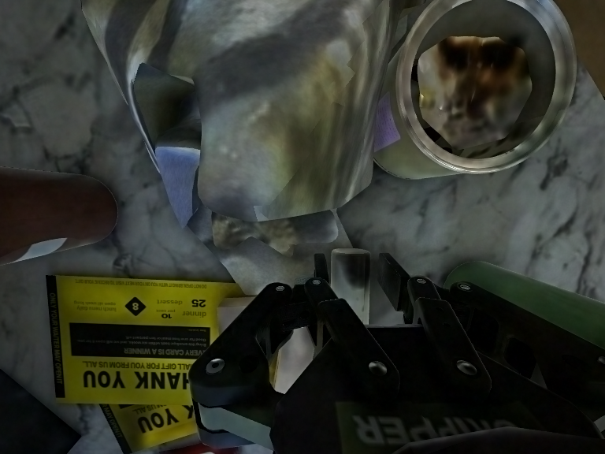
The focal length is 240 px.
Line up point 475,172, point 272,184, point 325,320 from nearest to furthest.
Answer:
point 272,184 < point 325,320 < point 475,172

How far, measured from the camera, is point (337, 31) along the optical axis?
0.067 m

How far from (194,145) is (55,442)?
0.254 metres

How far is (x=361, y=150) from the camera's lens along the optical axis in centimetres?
11.6

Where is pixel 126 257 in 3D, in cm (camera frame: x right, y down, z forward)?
(-13.0, 2.2, 17.5)

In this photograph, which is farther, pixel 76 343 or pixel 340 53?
pixel 76 343

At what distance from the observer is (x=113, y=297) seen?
0.176m

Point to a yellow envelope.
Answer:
[138,419]

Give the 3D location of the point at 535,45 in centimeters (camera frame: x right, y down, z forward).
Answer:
(11.7, -9.1, 11.9)

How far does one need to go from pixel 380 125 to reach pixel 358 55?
7.0 centimetres

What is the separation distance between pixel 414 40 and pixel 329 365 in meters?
0.137

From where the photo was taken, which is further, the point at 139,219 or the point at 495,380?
the point at 139,219

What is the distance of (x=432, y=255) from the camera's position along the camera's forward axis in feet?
0.604

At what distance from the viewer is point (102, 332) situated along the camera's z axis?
179mm

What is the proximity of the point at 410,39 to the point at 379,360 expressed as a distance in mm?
128

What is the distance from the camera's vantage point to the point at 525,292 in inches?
5.13

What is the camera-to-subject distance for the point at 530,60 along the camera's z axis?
0.124 meters

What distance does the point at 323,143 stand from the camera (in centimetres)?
7.6

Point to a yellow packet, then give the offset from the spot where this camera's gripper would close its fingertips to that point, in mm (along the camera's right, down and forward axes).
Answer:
(94,361), offset (-192, 76, 13)
